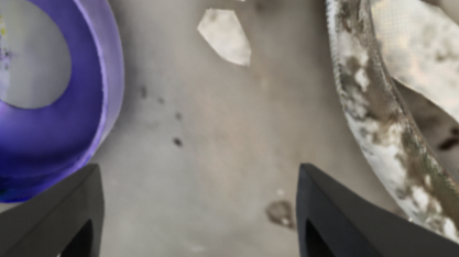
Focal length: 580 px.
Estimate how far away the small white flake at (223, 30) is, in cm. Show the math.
Physical size ≈ 2.4 cm
Edge pixels: (206, 10), (249, 60)
Apparent size = √((249 − 206)² + (60 − 10)²) = 66 px
Distance = focal length × physical size / apparent size = 580 × 2.4 / 66 = 21.1 cm
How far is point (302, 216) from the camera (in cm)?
13.7
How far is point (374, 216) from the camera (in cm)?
9.9
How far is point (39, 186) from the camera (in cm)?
22.5
